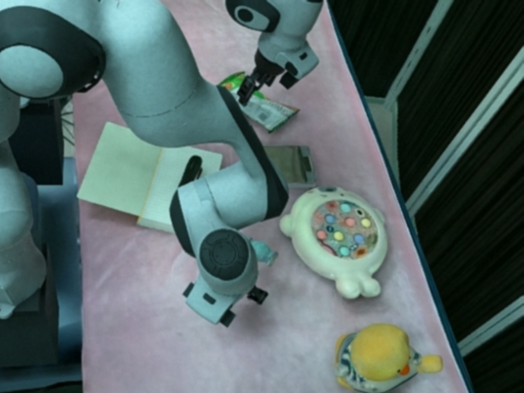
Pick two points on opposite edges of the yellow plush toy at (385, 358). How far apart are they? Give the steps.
Physical size ~ 12.0 cm
Edge pixels: (372, 324), (396, 388)
Size in the image = sqrt((396 - 372)**2 + (388 - 324)**2) = 68 px
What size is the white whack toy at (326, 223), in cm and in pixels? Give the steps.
Physical size ~ 22.4 cm
Edge pixels: (297, 198), (378, 268)
Size in the image = sqrt((378 - 297)**2 + (268 - 198)**2) = 107 px
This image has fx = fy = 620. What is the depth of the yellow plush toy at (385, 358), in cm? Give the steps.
Depth = focal length * physical size / size in the image = 620 * 12.0 / 68 = 109.4 cm
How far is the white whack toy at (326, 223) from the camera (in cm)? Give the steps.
Depth = focal length * physical size / size in the image = 620 * 22.4 / 107 = 129.8 cm
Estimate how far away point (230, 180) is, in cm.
91.9
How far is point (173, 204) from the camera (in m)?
0.933
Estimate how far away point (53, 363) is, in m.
1.453
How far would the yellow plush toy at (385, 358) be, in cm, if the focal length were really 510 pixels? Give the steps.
Depth = focal length * physical size / size in the image = 510 * 12.0 / 68 = 90.0 cm
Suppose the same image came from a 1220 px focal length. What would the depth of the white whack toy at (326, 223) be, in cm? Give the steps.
Depth = focal length * physical size / size in the image = 1220 * 22.4 / 107 = 255.4 cm
